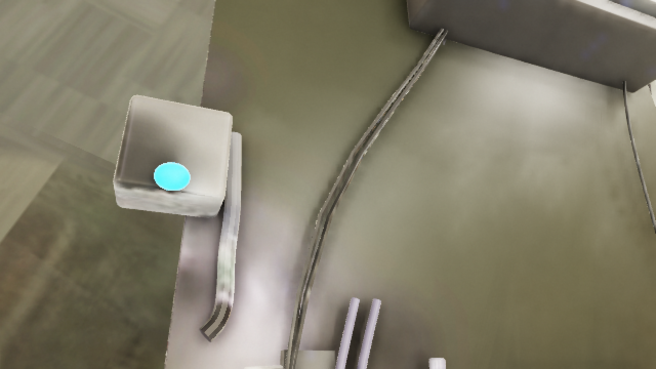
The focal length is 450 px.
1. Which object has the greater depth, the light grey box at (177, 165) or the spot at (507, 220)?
spot at (507, 220)
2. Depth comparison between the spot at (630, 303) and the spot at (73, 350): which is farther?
spot at (73, 350)
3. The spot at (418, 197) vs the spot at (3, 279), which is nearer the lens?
spot at (418, 197)
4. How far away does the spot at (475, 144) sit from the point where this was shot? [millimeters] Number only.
463
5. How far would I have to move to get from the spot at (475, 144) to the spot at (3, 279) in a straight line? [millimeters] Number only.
951
